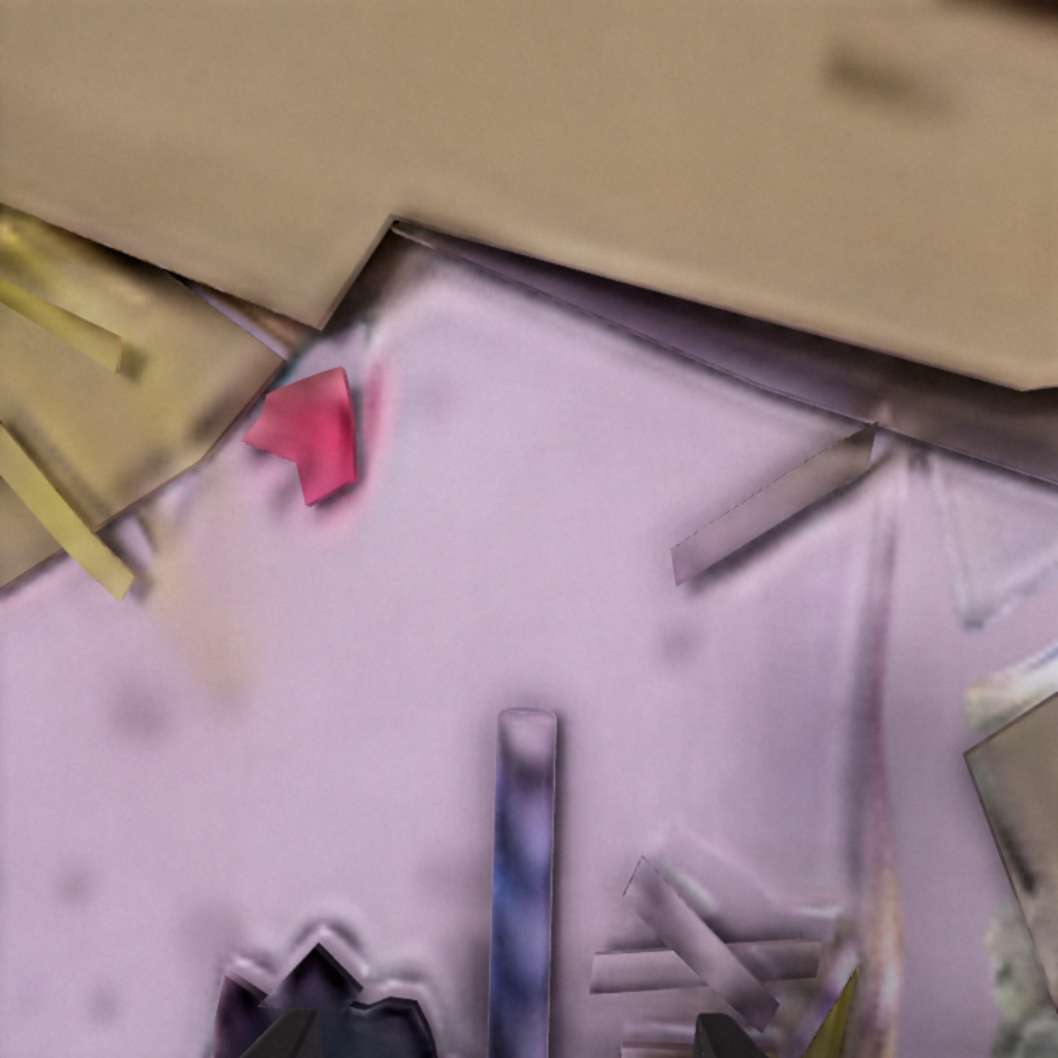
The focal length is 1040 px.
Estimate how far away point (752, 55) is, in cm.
13.2
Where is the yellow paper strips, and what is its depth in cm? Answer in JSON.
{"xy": [820, 1049], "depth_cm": 13.1}
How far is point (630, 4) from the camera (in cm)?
13.5
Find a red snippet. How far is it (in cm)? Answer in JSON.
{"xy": [316, 437], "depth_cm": 14.4}
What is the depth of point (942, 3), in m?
0.129
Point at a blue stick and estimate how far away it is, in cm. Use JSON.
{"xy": [525, 781], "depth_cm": 13.5}
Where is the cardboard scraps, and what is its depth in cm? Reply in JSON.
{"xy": [661, 907], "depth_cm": 13.0}
